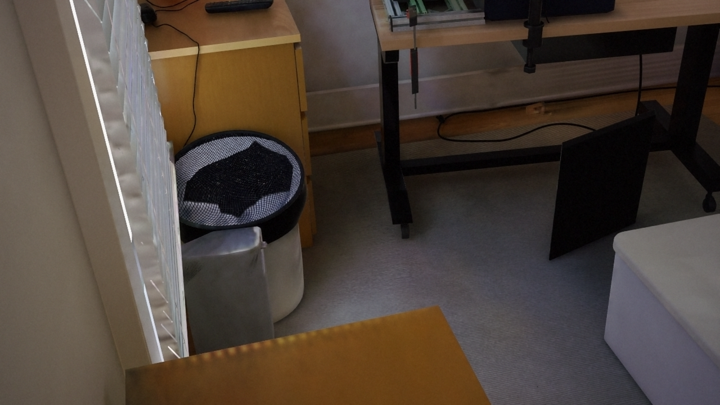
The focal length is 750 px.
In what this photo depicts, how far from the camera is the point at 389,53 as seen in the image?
2.22 m

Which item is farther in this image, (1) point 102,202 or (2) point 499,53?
(2) point 499,53

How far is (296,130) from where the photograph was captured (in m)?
2.34

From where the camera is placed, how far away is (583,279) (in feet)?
7.83

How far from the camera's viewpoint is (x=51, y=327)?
2.719 feet

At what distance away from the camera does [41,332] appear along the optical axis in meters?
0.79

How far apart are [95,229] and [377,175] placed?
1938 mm

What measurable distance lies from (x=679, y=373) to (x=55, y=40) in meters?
1.54

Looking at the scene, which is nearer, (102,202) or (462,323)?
(102,202)

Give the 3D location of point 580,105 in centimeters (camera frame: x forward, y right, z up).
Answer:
(340.9, 99.4, 43.8)

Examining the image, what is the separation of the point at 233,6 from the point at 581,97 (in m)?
1.80

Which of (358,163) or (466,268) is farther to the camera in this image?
(358,163)

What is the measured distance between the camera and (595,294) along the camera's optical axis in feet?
7.63

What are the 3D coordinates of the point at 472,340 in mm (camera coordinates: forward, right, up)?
(2181, 326, -397)

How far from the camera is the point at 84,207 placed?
1.06 metres

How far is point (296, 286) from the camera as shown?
2287mm

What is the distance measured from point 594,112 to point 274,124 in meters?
1.67

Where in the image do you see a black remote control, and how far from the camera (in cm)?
(212, 7), 233.4 cm

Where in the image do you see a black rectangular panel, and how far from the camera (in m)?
[603,164], 2.366 m
